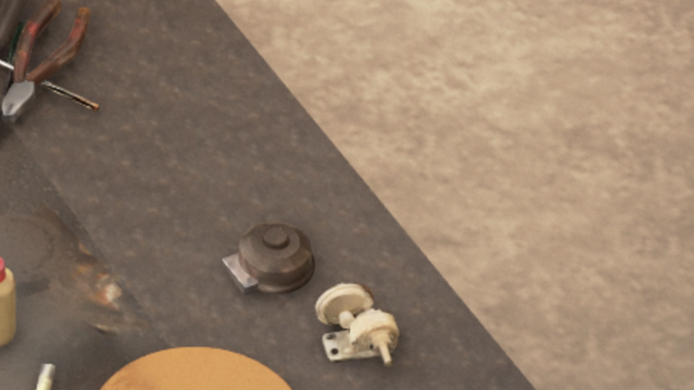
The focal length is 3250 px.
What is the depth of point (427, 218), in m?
3.871
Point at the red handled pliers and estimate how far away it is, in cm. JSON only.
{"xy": [20, 88], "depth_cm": 328.9}
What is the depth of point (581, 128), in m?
3.997
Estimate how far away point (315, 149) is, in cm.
327.9
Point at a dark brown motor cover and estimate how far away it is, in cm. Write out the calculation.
Pixel: (286, 263)
Endpoints: (223, 257), (314, 257)
Size in the image = 314 - 223 = 91 px
Actual size ≈ 8.9 cm
Distance = focal length * actual size / size in the image = 3250 * 8.9 / 91 = 317.9 cm
